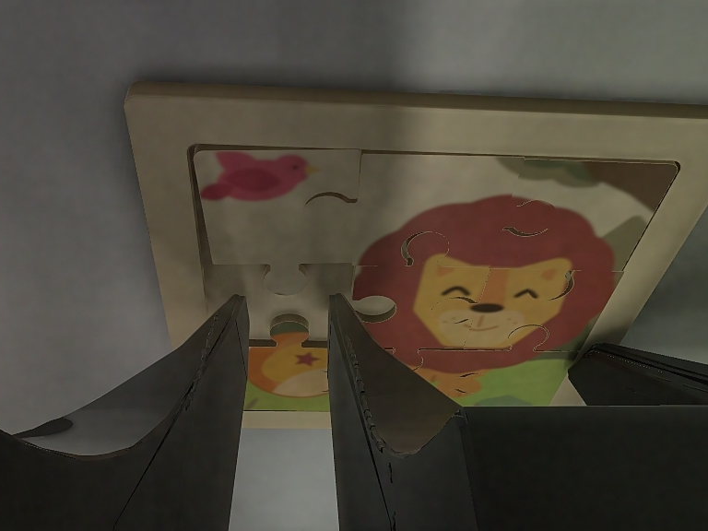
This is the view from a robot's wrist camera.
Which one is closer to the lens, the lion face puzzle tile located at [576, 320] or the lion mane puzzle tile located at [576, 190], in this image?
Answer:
the lion mane puzzle tile
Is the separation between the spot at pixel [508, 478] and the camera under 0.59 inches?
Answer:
nope
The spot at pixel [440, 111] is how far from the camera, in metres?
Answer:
~0.114 metres
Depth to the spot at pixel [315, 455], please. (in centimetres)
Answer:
~21.6 centimetres
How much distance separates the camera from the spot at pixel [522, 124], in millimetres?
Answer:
~117 millimetres
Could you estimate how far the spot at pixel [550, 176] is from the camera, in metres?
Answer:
~0.126 metres
